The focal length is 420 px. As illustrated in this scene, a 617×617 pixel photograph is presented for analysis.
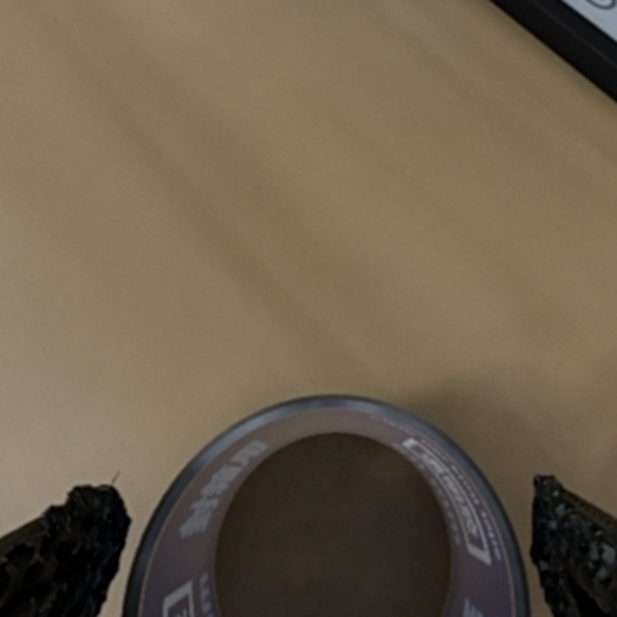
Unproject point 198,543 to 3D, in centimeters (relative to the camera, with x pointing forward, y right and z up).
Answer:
(12.0, -2.7, -6.7)

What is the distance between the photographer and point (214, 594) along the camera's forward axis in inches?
5.17

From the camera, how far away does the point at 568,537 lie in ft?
0.231

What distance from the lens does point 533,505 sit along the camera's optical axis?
8.4 cm

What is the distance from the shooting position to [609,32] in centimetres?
20.0

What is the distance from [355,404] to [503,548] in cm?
4.5

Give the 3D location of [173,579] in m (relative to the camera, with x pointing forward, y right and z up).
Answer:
(0.104, -0.030, -0.066)

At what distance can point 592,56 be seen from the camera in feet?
0.636

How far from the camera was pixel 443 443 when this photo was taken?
0.304 feet

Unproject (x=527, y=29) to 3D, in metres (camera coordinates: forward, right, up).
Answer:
(0.217, 0.123, 0.148)

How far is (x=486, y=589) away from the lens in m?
0.095

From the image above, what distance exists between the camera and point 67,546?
0.265 ft

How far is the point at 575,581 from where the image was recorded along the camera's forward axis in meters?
0.070
